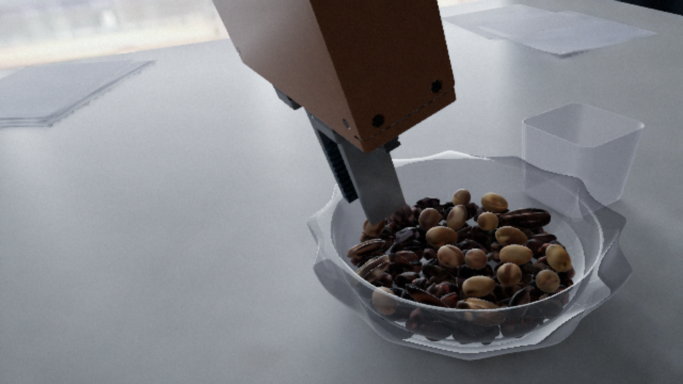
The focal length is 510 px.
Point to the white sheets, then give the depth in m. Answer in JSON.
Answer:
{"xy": [54, 82], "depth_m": 0.832}

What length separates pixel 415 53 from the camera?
0.587 feet

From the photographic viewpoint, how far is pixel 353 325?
307 millimetres

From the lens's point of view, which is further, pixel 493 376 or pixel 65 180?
pixel 65 180

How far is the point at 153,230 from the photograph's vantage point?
421 millimetres

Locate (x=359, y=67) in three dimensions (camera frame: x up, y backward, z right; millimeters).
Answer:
(42, -171, 6)

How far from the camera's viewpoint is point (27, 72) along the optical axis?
912 millimetres

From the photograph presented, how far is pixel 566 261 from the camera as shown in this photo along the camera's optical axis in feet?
0.934

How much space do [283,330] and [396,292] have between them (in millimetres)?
75

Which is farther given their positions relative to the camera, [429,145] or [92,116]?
[92,116]

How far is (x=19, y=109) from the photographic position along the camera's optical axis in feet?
2.378

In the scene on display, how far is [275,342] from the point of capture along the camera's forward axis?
301 mm

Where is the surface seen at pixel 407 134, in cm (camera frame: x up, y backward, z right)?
(6.1, -53.9, 7.0)

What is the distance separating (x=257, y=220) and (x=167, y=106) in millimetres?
351

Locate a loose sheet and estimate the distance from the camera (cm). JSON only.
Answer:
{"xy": [548, 40], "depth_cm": 79.7}

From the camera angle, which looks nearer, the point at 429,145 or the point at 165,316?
the point at 165,316

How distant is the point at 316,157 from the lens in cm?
51.2

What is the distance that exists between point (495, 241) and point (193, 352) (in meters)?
0.201

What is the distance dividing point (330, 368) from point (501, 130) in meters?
0.341

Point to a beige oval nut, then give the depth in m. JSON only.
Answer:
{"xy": [438, 240], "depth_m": 0.316}
